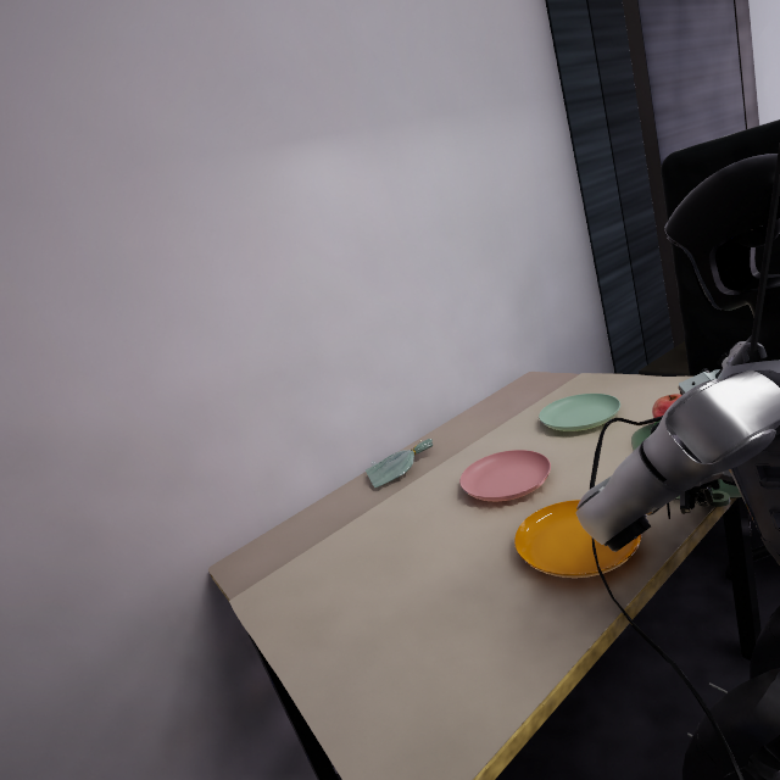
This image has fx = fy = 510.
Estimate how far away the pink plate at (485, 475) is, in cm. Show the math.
Actual size ≈ 18.8 cm
Edges: (460, 484), (550, 466)
Size in the image = sqrt((550 - 460)^2 + (484 - 466)^2) = 92 px
Distance from the camera = focal length * actual size / size in the image = 510 * 18.8 / 92 = 104.2 cm
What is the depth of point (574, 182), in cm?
177.2
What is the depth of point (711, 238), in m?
0.534
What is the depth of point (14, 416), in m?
0.915
